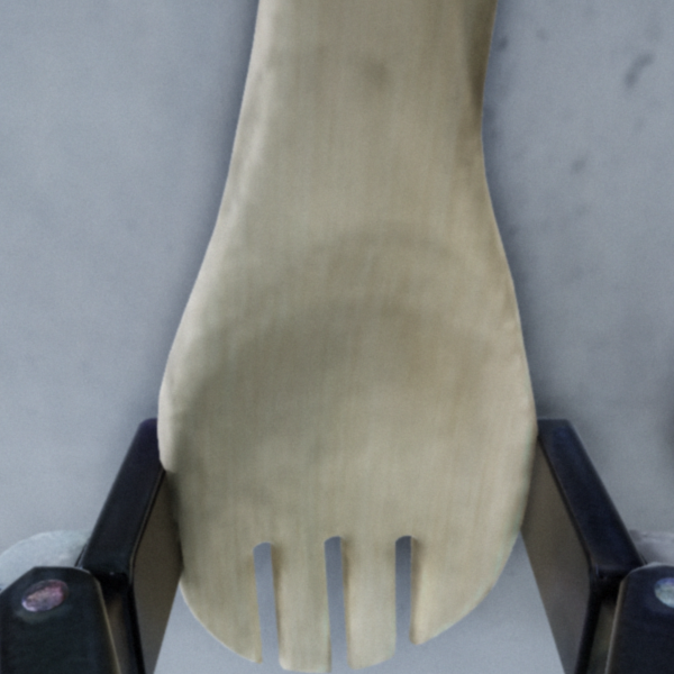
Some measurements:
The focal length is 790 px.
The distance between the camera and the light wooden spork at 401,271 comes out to 0.104 m.
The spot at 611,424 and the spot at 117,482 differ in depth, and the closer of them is the spot at 117,482.
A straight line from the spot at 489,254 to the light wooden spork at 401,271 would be 0.012 m long.
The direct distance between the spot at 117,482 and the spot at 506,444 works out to 0.059 m.
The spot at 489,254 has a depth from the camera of 0.104 m.
